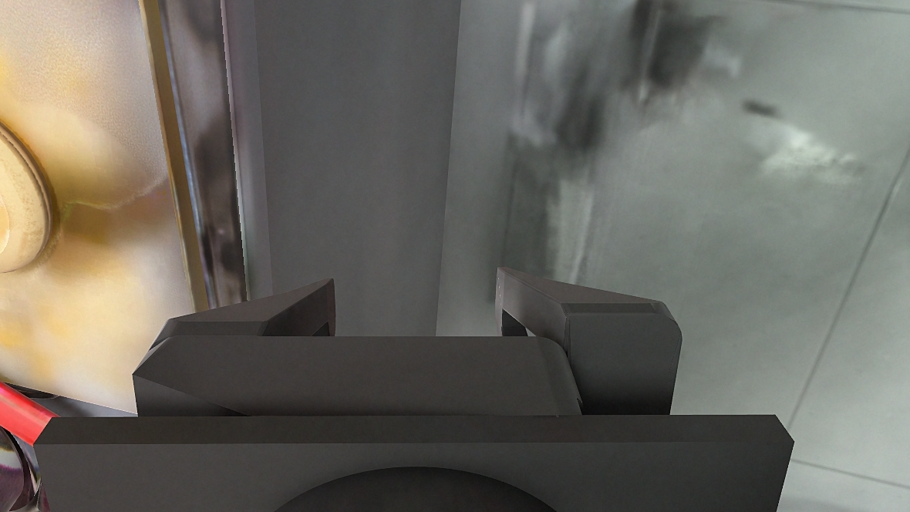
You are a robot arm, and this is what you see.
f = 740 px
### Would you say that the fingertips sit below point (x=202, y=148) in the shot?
Yes.

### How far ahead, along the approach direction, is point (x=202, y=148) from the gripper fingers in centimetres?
Point (x=202, y=148): 20.5 centimetres.

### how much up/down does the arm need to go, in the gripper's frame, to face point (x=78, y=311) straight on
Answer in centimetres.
Approximately 13.7 centimetres down.

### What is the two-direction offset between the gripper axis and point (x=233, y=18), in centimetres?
It's 9.0 centimetres left and 4.8 centimetres up in the gripper's frame.

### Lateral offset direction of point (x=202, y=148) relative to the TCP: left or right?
Left for point (x=202, y=148).

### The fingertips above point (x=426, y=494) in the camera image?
Yes.

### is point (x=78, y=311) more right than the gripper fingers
No

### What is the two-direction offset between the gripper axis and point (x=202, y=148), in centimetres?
Go 11.6 centimetres left and 2.1 centimetres down.

